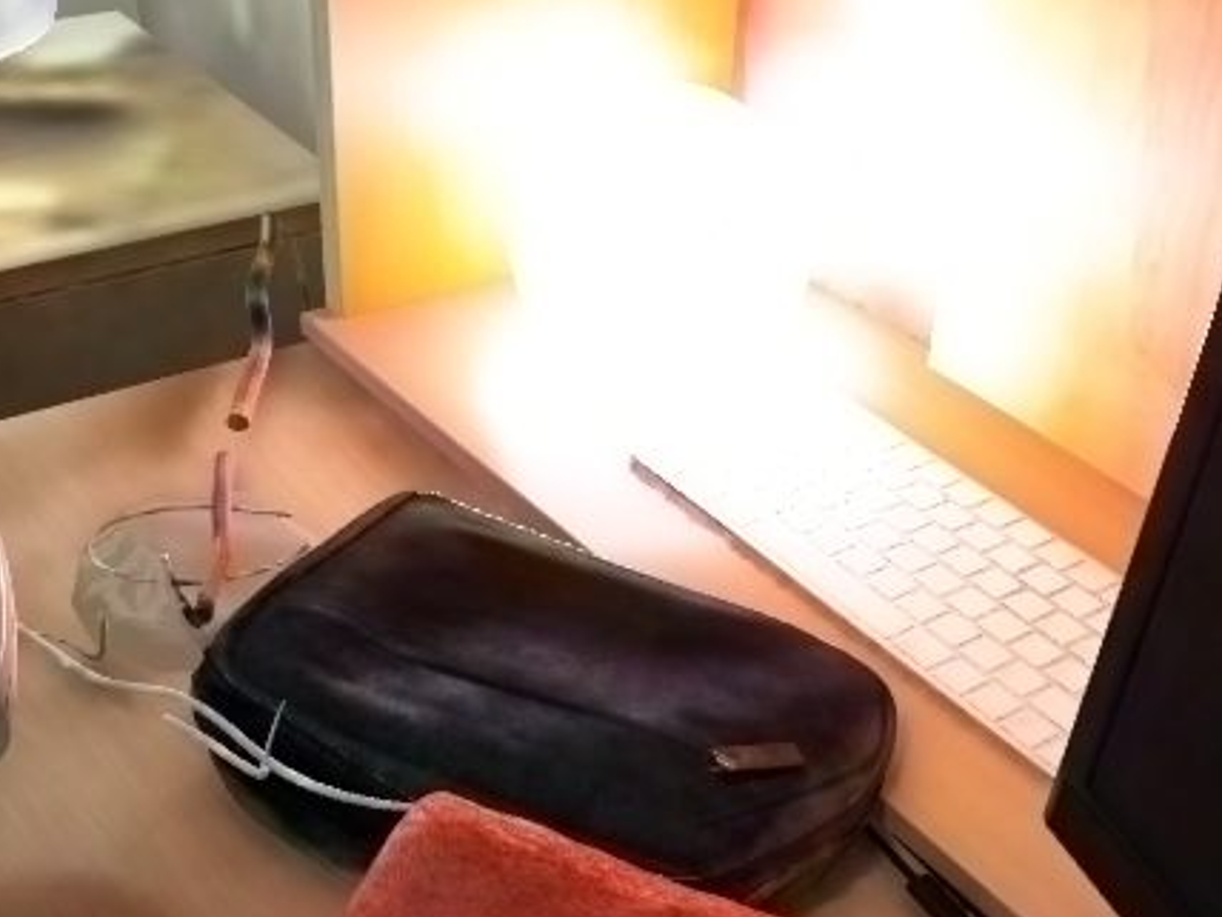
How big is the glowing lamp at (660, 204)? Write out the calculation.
True size ≈ 14.0 cm
Edge pixels: (660, 79), (660, 385)
Size in the image = 385 − 79 = 306 px
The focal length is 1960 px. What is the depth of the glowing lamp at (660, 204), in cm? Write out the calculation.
Depth = focal length × true size ÷ size in the image = 1960 × 14.0 ÷ 306 = 89.7 cm
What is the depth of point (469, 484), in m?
0.90
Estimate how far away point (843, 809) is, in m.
0.67
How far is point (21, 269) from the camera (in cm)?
115.2
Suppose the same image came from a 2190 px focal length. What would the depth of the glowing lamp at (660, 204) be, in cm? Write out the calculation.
Depth = focal length × true size ÷ size in the image = 2190 × 14.0 ÷ 306 = 100.2 cm
